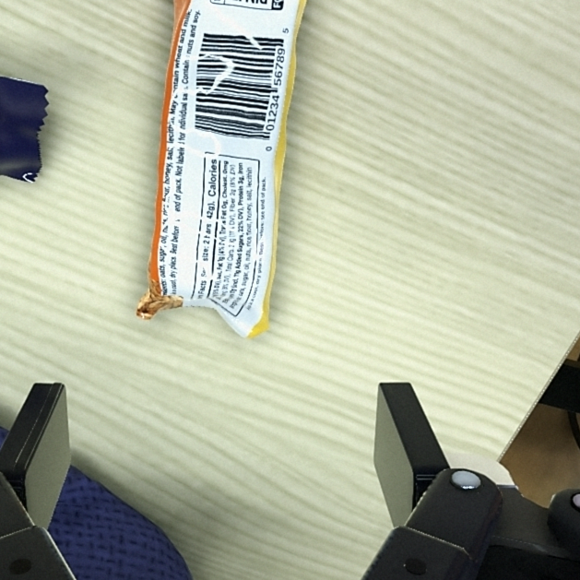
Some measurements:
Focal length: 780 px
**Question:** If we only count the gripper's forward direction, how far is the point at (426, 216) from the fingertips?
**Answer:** Approx. 101 mm.

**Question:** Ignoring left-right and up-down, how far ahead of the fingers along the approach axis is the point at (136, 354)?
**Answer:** Approx. 101 mm.

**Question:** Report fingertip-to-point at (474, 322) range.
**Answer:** Approx. 140 mm.

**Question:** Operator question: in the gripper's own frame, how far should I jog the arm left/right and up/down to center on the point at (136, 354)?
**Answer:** Left: 33 mm and down: 35 mm.

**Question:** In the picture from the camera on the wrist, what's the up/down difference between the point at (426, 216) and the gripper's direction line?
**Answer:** Up: 19 mm.

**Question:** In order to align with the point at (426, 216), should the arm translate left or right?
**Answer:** Right.

